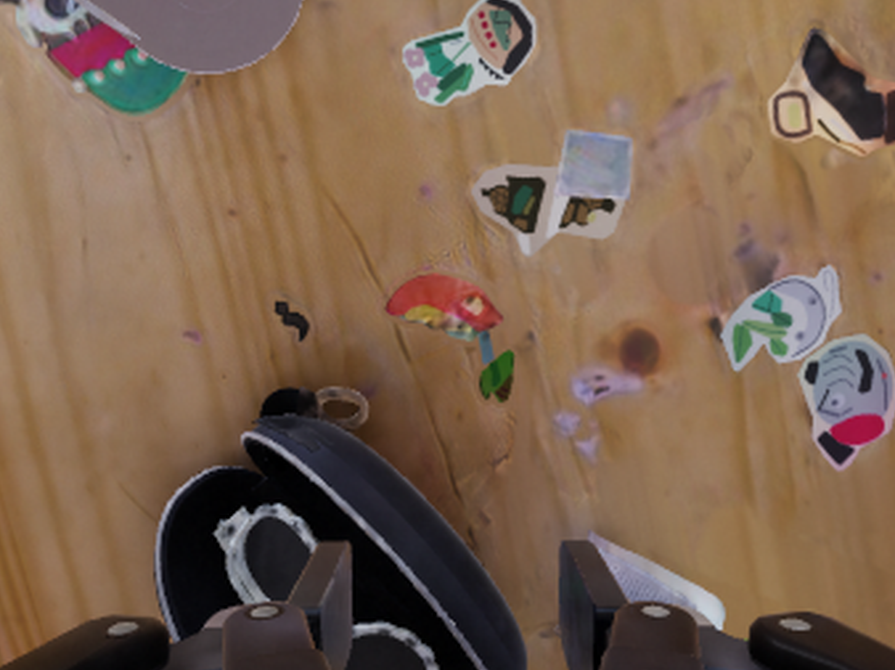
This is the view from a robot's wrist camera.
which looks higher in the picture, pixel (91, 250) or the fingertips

pixel (91, 250)

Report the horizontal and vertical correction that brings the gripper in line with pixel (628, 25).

0.080 metres to the right / 0.183 metres up

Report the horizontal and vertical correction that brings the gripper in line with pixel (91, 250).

0.156 metres to the left / 0.081 metres up

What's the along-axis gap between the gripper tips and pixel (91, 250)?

0.184 metres

